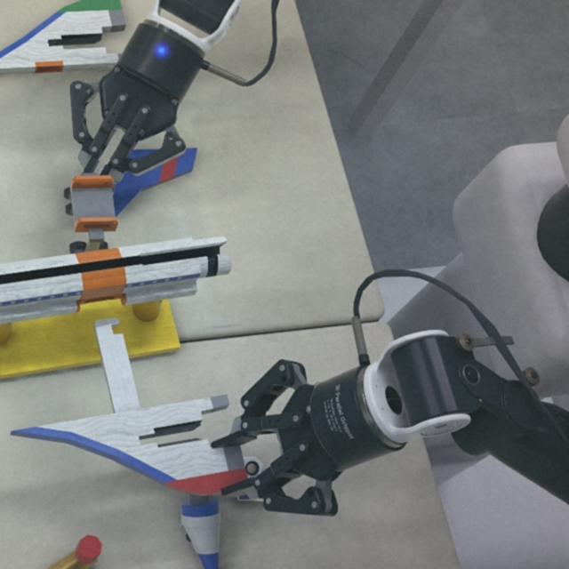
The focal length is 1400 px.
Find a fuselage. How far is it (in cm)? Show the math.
Pixel: (166, 267)
Edges: (51, 256), (59, 315)
Size in pixels = sqrt((59 - 51)^2 + (315 - 256)^2) = 60 px
Actual size: about 5.6 cm
Depth = focal length * actual size / size in pixels = 1400 * 5.6 / 60 = 130.7 cm
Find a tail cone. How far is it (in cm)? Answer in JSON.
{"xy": [201, 524], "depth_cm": 128.2}
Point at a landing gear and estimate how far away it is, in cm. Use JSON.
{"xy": [93, 206], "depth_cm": 135.4}
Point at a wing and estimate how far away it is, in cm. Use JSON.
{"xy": [100, 438], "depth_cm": 122.9}
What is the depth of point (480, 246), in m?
1.50
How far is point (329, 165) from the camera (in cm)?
150.8
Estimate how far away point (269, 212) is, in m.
1.47
